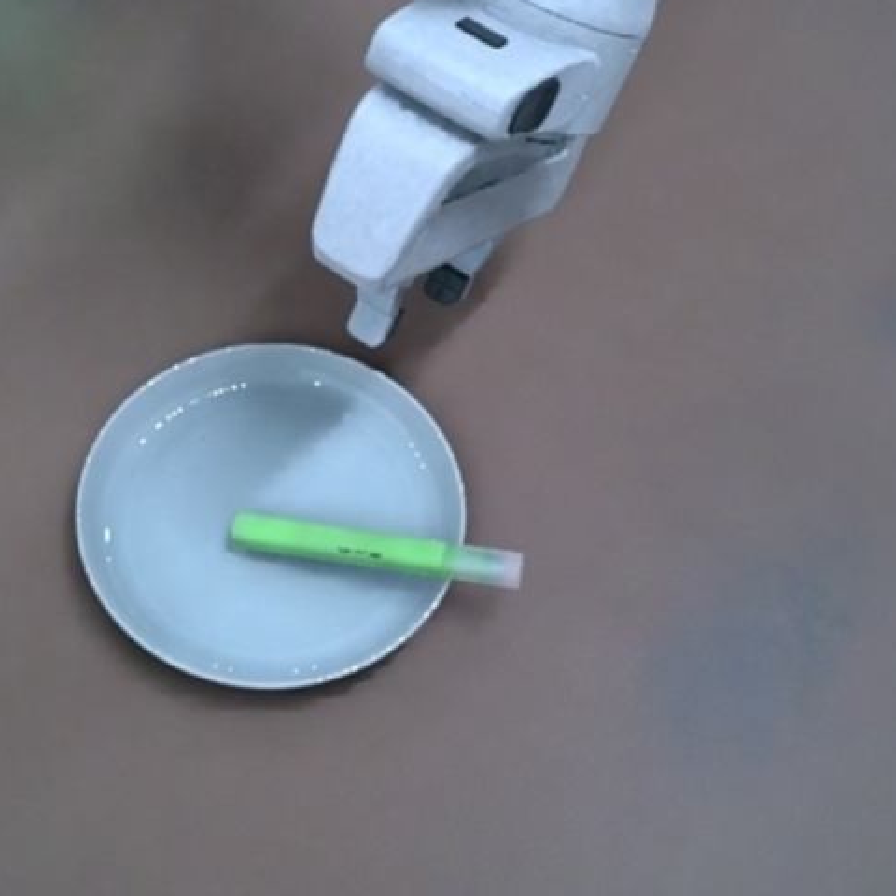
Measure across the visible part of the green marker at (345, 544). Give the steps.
True size ≈ 10.1 cm
Edge pixels: (231, 528), (442, 559)
Size in pixels = √((442 − 231)² + (559 − 528)²) = 213 px
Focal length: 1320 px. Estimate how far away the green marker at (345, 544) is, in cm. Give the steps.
Distance = focal length × true size / size in pixels = 1320 × 10.1 / 213 = 62.6 cm
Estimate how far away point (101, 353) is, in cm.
69.5
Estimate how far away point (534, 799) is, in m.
0.579
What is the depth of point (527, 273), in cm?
75.0
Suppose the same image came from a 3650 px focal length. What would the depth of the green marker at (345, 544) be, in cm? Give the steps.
Distance = focal length × true size / size in pixels = 3650 × 10.1 / 213 = 173.1 cm
